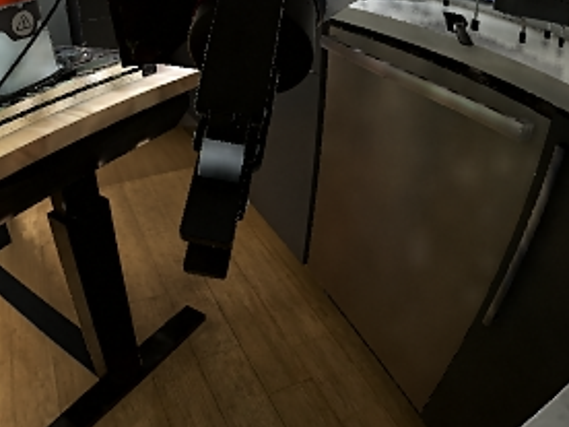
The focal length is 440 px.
The dishwasher door at pixel column 378, row 246 and the surface at column 495, row 409 differ in depth, and the closer of them is the surface at column 495, row 409.
The surface at column 310, row 407 and the surface at column 541, row 163 differ in depth, and the closer of them is the surface at column 541, row 163.
The surface at column 141, row 250 and the surface at column 194, row 52 differ in depth, and the closer of them is the surface at column 194, row 52.
